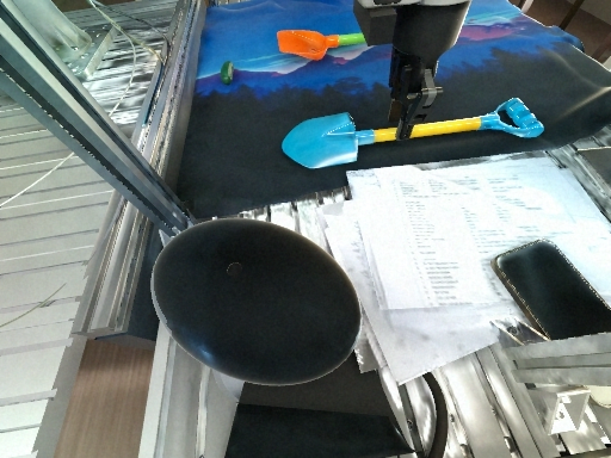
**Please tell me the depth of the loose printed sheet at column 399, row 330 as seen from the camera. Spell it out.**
two hundred fifty-seven millimetres

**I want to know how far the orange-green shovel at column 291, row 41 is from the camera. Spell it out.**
five hundred eighty-two millimetres

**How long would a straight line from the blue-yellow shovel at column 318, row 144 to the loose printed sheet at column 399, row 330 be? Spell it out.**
two hundred ninety-two millimetres

